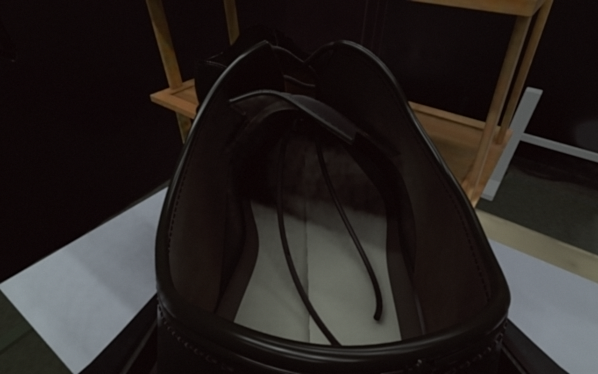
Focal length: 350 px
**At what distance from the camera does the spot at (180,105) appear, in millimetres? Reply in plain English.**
The range from the camera to the spot at (180,105) is 501 mm.

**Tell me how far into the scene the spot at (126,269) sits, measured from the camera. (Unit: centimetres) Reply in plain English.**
From where the picture was taken, the spot at (126,269) is about 50.8 cm away.

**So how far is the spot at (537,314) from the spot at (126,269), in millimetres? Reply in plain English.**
The Euclidean distance from the spot at (537,314) to the spot at (126,269) measures 574 mm.

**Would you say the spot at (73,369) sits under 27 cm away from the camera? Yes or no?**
No

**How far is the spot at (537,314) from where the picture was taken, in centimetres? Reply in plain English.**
In this image, the depth of the spot at (537,314) is roughly 46.6 cm.

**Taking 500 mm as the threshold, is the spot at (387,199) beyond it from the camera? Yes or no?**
No

